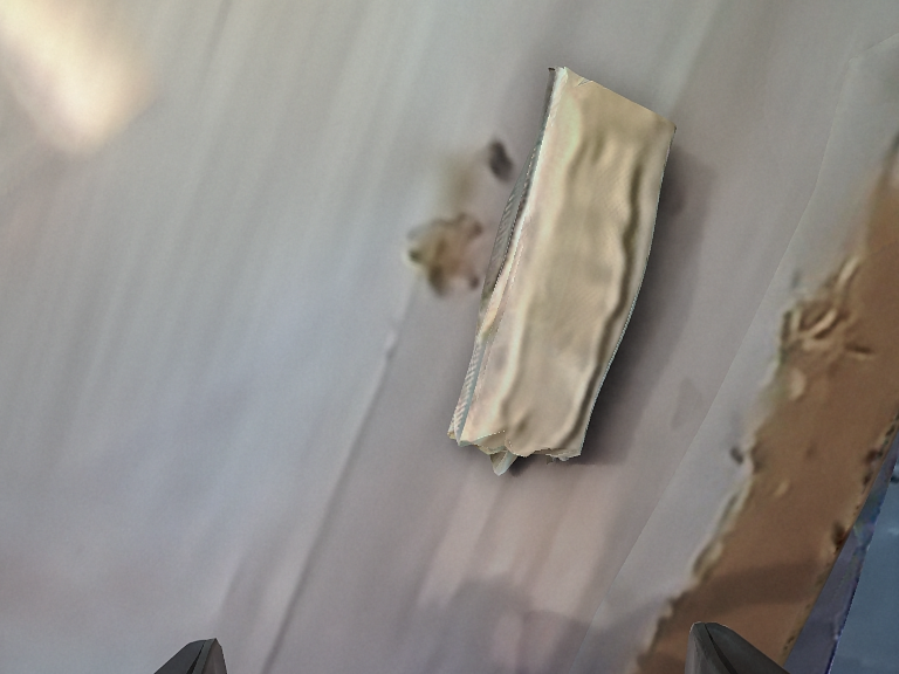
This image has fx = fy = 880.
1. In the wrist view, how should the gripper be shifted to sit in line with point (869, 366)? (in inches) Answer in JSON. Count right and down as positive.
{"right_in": 3, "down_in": 0}
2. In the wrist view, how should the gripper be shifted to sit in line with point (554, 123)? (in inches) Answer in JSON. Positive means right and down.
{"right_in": 1, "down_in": -2}
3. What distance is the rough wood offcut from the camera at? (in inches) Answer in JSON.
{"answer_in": 5}
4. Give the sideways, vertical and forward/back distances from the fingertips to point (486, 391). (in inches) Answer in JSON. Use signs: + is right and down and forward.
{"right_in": 0, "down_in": 0, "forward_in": 2}
